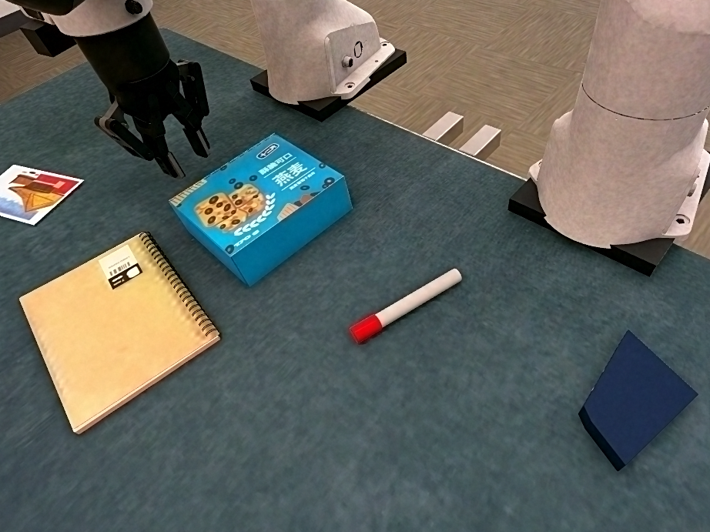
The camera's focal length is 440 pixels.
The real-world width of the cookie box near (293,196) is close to 16.9 cm.
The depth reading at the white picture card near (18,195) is 64.0 cm.
